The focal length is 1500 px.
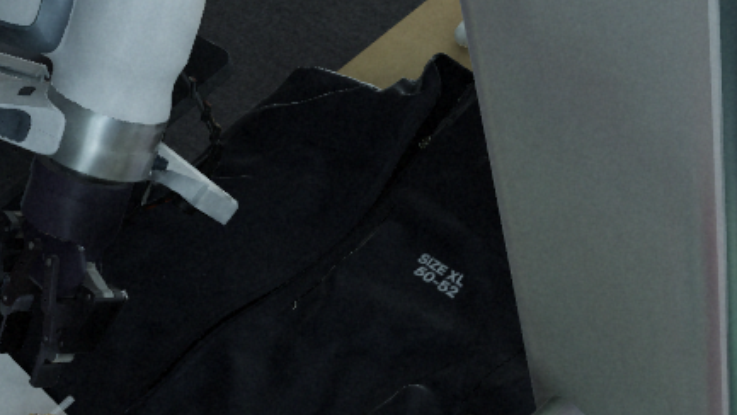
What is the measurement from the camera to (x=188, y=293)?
4.227 ft

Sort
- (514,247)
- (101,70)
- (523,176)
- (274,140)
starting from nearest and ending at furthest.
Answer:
(523,176) < (514,247) < (101,70) < (274,140)

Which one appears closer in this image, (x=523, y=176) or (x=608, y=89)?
(x=608, y=89)

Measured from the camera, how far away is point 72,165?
104.1 centimetres

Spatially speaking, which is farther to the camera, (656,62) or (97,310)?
(97,310)

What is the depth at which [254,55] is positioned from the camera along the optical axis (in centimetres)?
265.6

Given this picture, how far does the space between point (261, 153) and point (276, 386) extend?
28.2 centimetres

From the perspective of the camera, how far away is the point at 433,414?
1143mm

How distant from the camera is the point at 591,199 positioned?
0.763m

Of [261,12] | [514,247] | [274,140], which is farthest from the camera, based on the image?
[261,12]

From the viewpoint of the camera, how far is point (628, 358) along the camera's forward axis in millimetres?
842

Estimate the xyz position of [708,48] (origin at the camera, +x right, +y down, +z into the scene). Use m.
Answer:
(0.138, -0.065, 0.617)

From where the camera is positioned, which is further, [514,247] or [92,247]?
[92,247]

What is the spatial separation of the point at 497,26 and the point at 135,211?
68.1 centimetres

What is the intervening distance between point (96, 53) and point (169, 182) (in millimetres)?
127

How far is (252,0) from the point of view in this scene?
9.077ft

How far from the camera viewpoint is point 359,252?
127.1 cm

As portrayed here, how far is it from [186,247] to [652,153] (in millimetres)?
697

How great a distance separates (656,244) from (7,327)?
579 millimetres

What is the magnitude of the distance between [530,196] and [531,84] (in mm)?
91

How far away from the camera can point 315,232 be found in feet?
4.329

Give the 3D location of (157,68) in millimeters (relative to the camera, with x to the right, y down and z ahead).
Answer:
(-145, -95, 1028)

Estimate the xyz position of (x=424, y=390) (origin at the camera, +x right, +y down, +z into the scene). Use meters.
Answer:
(0.043, 0.140, 1.150)
